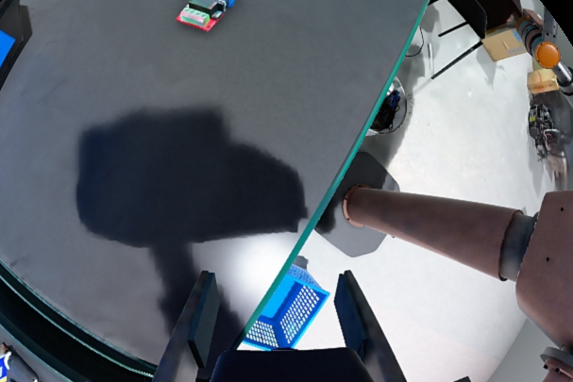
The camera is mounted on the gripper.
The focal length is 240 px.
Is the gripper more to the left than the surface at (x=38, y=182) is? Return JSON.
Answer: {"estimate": false}
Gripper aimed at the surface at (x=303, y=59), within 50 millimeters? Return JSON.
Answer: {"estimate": false}
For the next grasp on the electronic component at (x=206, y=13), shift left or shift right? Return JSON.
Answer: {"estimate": "left"}
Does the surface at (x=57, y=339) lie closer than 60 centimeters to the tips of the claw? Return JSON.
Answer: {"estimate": true}
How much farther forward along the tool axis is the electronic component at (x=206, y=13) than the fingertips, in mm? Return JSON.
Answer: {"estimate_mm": 92}
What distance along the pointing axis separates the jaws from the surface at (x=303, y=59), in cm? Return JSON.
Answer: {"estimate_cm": 10}
